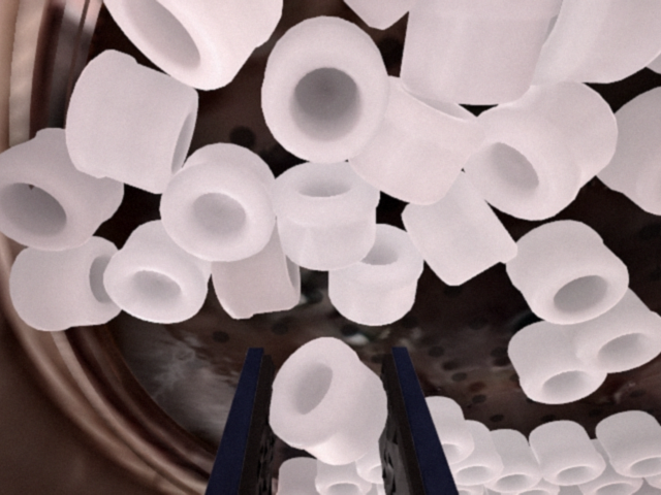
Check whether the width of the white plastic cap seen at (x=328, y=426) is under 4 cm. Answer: yes
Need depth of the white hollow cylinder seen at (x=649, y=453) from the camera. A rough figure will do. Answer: 14 cm
